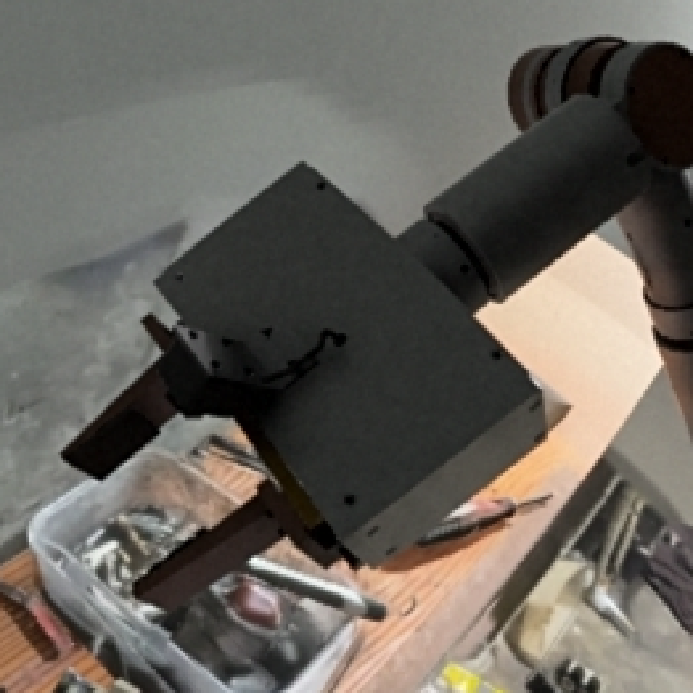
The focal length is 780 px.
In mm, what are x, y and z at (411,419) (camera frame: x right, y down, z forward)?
(21, 23, 254)

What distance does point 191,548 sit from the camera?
10.35 inches

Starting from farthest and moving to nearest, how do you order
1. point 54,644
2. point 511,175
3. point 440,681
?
point 440,681 > point 54,644 > point 511,175

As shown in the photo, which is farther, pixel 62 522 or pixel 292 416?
pixel 62 522

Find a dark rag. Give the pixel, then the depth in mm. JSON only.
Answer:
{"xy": [678, 564], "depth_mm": 1563}

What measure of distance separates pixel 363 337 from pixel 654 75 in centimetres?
17.1

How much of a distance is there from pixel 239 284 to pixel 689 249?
0.726 ft

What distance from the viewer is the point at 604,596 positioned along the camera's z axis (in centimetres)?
138.1

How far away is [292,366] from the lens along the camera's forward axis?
0.885 ft

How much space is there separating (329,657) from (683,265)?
0.32 metres

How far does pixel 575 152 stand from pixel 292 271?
0.12 metres

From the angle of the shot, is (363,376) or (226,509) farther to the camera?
(226,509)

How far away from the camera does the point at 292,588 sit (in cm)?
43.9

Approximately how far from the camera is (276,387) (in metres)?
0.27

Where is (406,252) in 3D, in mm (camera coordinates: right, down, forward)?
(22, -35, 287)

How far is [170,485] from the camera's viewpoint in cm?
50.9

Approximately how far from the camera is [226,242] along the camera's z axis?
315 mm

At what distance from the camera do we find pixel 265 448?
269mm
